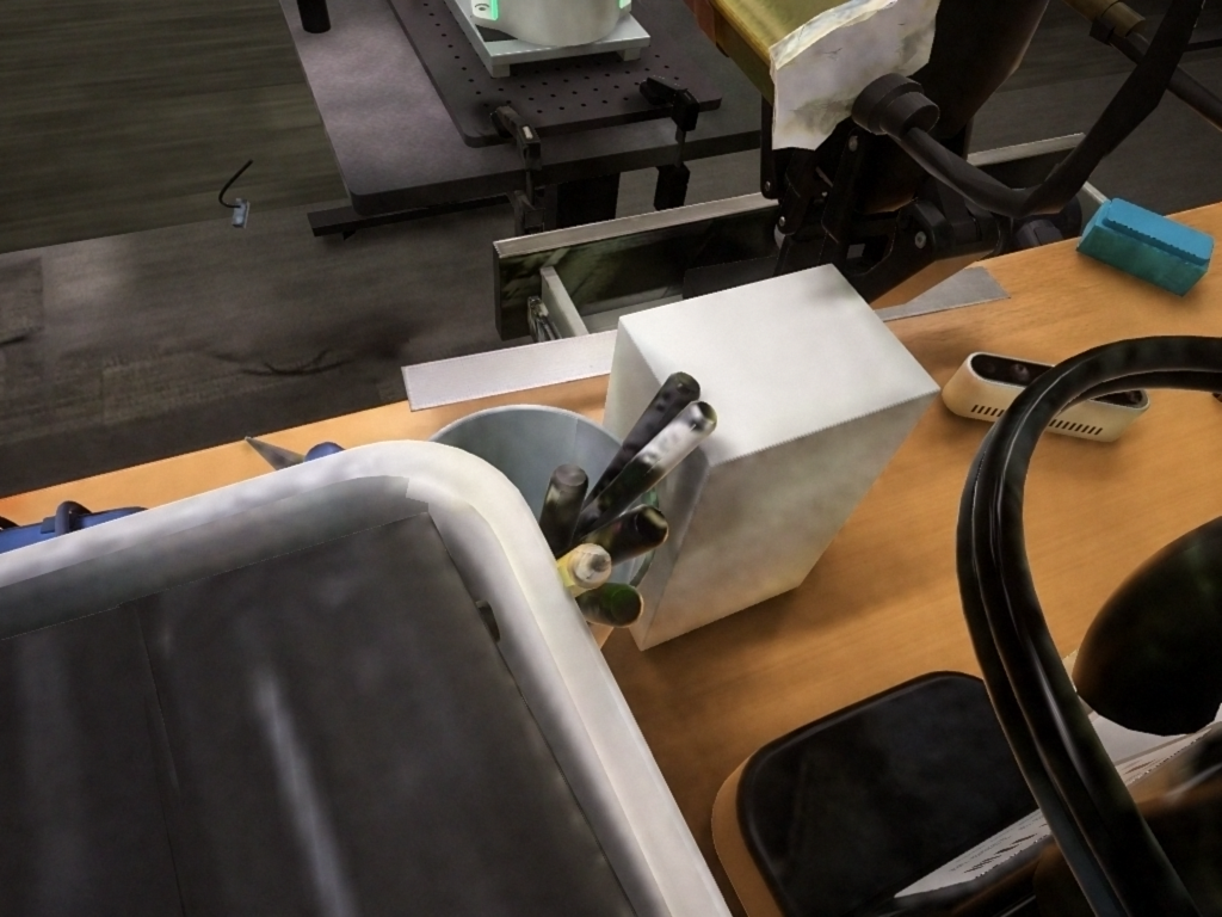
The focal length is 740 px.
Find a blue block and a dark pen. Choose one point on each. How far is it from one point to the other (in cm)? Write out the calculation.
Blue block: at (1166, 254), depth ≈ 42.4 cm
Dark pen: at (650, 471), depth ≈ 18.0 cm
Gap in the image plane ≈ 33.0 cm
Depth gap = 42.4 − 18.0 = 24.4 cm
Total distance = √(gap in the image plane² + depth gap²) = √(33.0² + 24.4²) = 41.0 cm
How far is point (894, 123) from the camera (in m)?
0.154
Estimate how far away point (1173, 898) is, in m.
0.078
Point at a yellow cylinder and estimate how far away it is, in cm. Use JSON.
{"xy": [585, 572], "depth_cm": 11.2}
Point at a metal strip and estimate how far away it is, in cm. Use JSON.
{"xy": [456, 379], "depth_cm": 31.7}
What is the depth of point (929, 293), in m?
0.377
